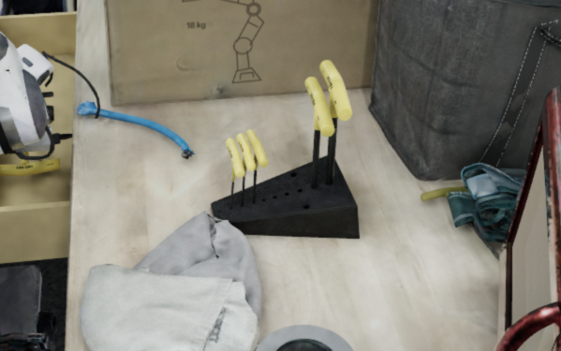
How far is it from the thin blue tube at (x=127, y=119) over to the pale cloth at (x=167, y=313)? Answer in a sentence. In the real scene, the thin blue tube at (x=127, y=119) and the pale cloth at (x=167, y=313) are separated by 49 cm, point to point.
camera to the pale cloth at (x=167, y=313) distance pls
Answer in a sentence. From the lens, the pale cloth at (x=167, y=313) is about 104 cm away.
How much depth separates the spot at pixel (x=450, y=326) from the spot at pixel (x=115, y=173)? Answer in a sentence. Compared with the spot at pixel (x=450, y=326), the spot at pixel (x=115, y=173) is farther from the lens by 24 cm.
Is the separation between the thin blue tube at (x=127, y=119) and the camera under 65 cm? no
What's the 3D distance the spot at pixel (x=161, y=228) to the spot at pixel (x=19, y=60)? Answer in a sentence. Taking depth into account, the spot at pixel (x=161, y=228) and the spot at pixel (x=19, y=60) are 36 cm apart.
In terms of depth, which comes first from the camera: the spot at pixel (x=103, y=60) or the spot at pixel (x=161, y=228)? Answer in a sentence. In the comparison between the spot at pixel (x=103, y=60) and the spot at pixel (x=161, y=228), the closer to the camera is the spot at pixel (x=161, y=228).
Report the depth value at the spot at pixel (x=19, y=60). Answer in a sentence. Seen from the camera, the spot at pixel (x=19, y=60) lies at a depth of 135 cm.
